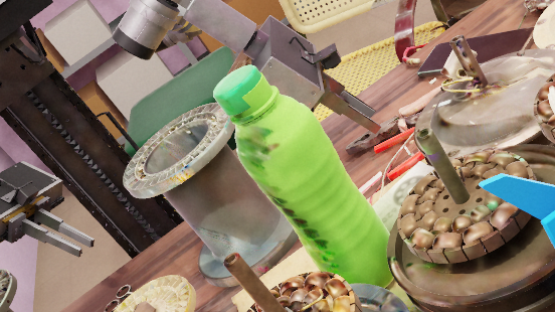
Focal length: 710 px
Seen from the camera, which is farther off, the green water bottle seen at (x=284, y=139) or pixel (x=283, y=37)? My answer is pixel (x=283, y=37).
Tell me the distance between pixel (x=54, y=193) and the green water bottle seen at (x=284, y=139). Somewhere around 21.7 inches.
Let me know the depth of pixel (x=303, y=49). About 36.2 inches from the camera.
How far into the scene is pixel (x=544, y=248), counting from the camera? 22.6 inches.
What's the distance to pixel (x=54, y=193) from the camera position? Around 41.4 inches.
